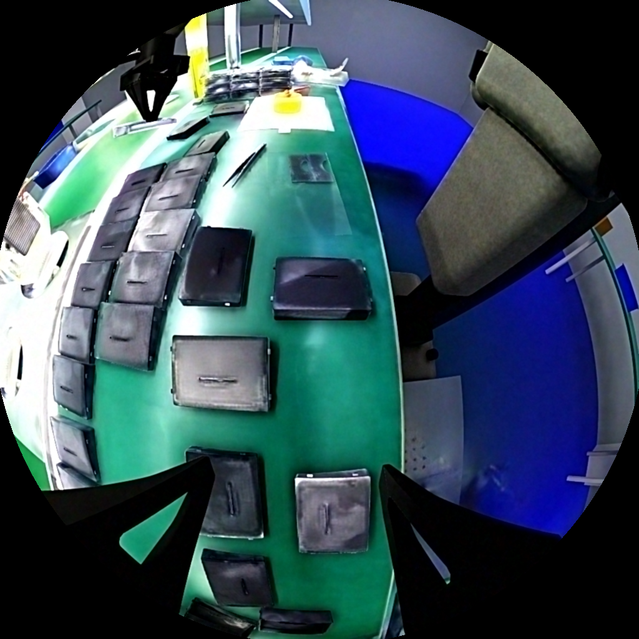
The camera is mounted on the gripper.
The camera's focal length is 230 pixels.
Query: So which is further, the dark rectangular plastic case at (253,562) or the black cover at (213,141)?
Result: Farther: the black cover
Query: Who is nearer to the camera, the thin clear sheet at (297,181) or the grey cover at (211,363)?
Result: The closer one is the grey cover.
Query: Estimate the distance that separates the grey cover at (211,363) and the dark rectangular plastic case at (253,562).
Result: About 17.7 cm apart.
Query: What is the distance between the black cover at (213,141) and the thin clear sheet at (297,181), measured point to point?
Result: Around 17.2 cm, point to point.
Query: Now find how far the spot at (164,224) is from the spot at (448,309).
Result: 58.1 cm or so.
